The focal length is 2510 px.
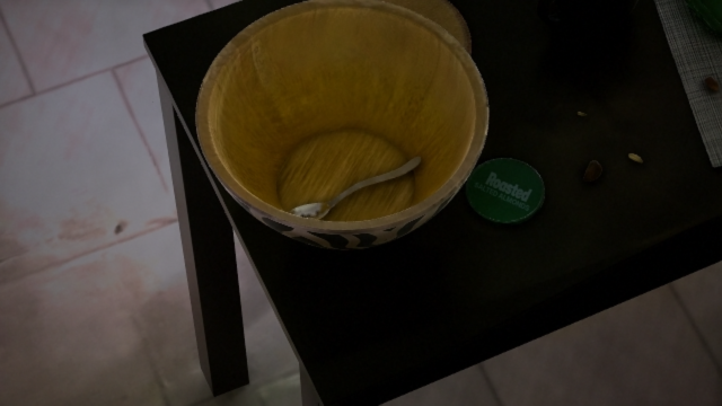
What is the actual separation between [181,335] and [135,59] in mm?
505

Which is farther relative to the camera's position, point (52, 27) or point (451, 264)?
point (52, 27)

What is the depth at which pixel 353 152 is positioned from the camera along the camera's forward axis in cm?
280.6

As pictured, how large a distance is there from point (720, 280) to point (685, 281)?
0.050m

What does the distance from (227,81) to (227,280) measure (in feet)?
1.997

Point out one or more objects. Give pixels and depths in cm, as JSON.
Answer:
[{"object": "green lid", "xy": [513, 181], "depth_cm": 279.3}, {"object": "metal spoon", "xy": [311, 211], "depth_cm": 275.4}]

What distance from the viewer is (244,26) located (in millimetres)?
2930

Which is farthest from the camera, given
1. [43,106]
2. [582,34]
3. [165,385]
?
[43,106]

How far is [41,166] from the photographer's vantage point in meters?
3.733

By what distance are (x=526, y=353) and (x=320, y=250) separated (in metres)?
0.848

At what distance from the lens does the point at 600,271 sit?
8.956ft

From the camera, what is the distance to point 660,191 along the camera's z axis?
9.148 ft

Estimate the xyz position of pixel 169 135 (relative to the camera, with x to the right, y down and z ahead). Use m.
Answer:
(-0.232, -0.081, 3.041)

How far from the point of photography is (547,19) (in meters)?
2.862

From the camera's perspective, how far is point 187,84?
2.884 meters

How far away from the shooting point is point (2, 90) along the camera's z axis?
12.514 ft

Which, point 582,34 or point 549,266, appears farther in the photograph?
point 582,34

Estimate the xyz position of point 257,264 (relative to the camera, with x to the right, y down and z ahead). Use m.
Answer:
(-0.113, 0.067, 2.742)
